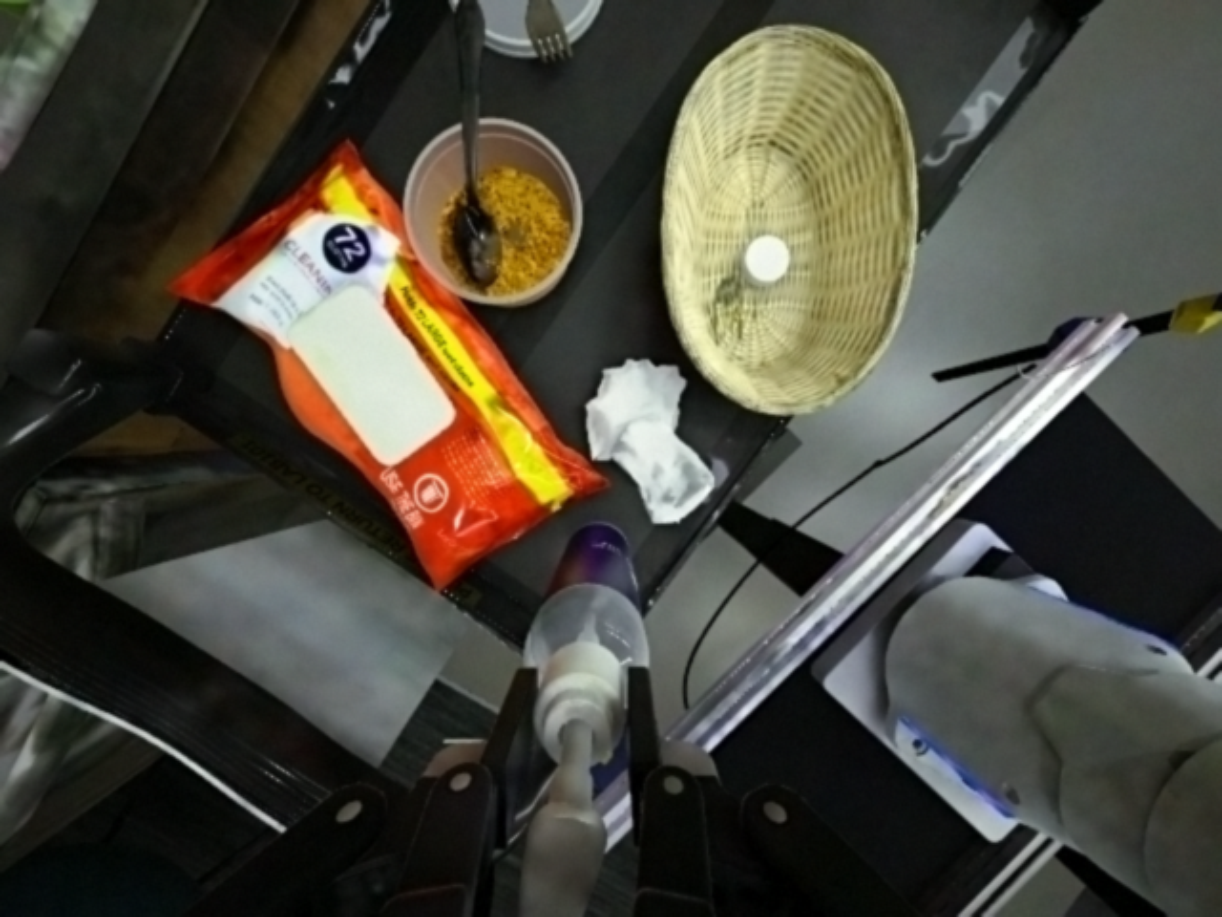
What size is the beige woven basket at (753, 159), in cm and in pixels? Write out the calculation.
Actual size ~ 24.0 cm
Edges: (789, 25), (789, 414)
Apparent size = 414 - 25 = 389 px
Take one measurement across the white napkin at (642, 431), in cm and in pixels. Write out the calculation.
Actual size ~ 12.6 cm
Edges: (623, 367), (669, 523)
Apparent size = sqrt((669 - 623)**2 + (523 - 367)**2) = 163 px
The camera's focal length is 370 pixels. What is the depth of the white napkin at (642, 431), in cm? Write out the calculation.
Depth = focal length * actual size / apparent size = 370 * 12.6 / 163 = 28.6 cm
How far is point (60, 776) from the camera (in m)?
0.456
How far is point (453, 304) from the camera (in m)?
0.250
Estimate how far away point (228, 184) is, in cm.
31.5
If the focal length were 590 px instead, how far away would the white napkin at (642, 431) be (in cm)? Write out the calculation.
Depth = focal length * actual size / apparent size = 590 * 12.6 / 163 = 45.6 cm
